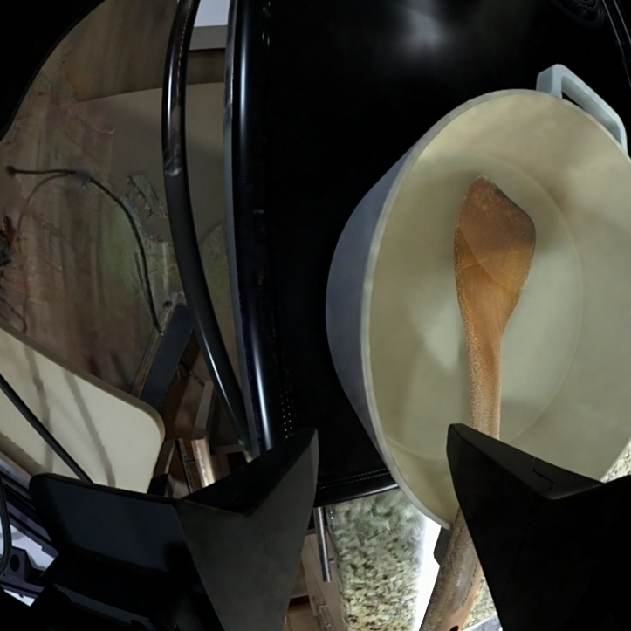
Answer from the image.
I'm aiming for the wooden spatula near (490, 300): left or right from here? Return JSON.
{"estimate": "right"}
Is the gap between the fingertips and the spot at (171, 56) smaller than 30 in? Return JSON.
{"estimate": true}
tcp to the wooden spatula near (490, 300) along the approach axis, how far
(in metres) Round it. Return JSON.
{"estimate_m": 0.13}
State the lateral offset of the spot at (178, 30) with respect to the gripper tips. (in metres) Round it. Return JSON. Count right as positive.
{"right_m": -0.17}
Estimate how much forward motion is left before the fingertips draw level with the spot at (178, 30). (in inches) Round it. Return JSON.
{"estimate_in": 7}
